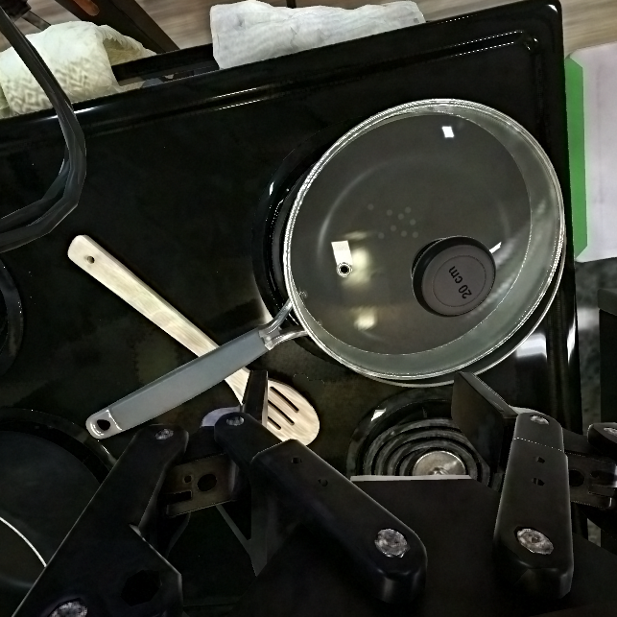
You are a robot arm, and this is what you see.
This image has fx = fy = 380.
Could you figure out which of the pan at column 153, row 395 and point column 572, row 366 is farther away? point column 572, row 366
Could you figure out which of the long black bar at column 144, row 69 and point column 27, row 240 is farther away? the long black bar at column 144, row 69
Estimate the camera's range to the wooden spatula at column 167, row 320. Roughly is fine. ~36 cm
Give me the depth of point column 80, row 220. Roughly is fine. ~35 cm
